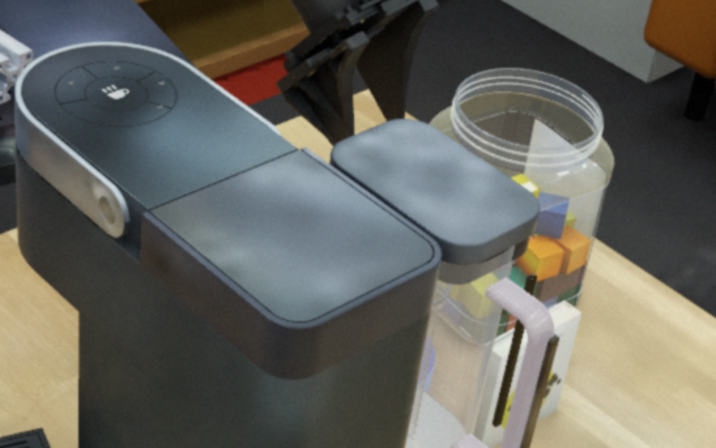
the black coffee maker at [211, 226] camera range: 0.8 metres.
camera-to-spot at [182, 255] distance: 0.8 metres.
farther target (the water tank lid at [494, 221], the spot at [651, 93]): The spot at [651, 93].
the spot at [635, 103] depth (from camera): 3.0 metres.
